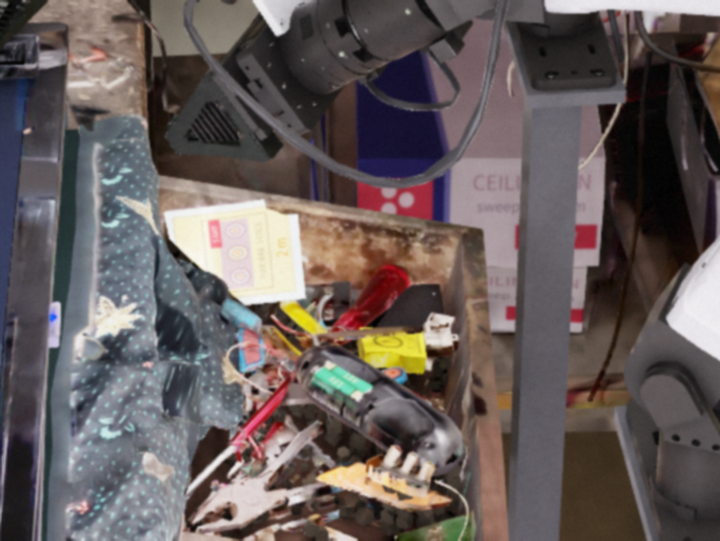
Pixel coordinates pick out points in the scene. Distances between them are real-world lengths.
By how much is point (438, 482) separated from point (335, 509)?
0.10 m

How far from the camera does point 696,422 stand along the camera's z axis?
1.84 m

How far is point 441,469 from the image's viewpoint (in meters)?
2.18

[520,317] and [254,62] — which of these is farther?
[520,317]

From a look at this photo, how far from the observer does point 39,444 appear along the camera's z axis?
1.83 metres

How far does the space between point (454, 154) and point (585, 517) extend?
1.52 metres

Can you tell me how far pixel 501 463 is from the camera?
2.18m

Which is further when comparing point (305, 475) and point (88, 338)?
point (305, 475)

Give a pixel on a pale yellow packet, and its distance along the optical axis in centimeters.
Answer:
(211,234), 239.1 centimeters

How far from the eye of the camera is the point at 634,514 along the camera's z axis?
3.17 m

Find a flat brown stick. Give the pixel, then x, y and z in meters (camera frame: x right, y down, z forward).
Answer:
(364, 332), at (0.003, 0.049, 2.329)

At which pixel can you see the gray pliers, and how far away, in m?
(245, 495), 2.171 m

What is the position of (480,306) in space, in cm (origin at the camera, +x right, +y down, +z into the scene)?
(9.6, 2.9, 234.6)

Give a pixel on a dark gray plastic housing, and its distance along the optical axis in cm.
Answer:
[401,424], 218.9 cm

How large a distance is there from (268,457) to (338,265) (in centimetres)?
23.8

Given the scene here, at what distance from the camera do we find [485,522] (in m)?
2.12

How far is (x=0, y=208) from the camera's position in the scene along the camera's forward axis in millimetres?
2048

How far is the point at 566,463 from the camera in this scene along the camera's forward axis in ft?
10.66

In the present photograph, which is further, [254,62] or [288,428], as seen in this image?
[288,428]

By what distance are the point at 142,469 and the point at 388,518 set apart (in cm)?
27.5

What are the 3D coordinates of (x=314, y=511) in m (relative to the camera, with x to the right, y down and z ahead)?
(-0.035, 0.182, 2.226)
